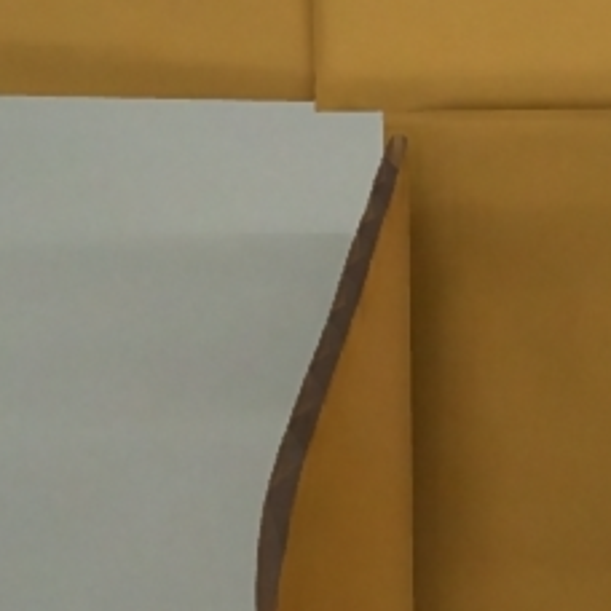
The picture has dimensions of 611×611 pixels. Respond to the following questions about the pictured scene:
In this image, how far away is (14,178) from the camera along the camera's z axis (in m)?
0.34

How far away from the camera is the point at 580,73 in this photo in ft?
0.32

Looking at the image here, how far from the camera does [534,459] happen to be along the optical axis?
0.10 m

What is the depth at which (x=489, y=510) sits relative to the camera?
0.348ft

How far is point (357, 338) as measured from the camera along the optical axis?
0.08 meters

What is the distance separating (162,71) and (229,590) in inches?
6.05

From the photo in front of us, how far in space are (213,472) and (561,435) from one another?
0.16 metres

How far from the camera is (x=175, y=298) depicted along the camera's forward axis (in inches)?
11.65

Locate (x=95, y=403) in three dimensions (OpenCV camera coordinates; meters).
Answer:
(-0.042, 0.020, 0.272)

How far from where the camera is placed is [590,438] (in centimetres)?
10.4

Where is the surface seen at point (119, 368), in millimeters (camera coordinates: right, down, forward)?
(-38, 13, 279)

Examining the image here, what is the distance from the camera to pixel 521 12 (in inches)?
3.74

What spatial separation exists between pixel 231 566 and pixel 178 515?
1.6cm

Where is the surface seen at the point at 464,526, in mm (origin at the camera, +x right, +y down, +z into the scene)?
(13, 18, 106)

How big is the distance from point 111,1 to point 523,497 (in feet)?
0.16

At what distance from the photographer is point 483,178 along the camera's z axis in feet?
0.32
